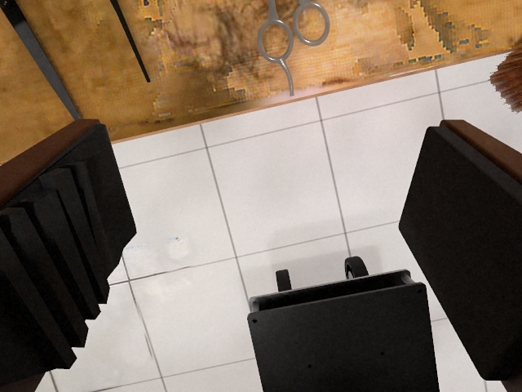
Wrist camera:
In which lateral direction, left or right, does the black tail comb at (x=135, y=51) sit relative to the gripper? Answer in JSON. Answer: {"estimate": "left"}
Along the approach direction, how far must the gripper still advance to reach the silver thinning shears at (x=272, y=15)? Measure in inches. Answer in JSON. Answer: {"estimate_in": 6.4}
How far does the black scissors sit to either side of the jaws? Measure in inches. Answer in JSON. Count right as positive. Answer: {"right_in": -5.2}
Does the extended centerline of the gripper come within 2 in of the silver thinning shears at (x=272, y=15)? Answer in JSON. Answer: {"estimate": true}
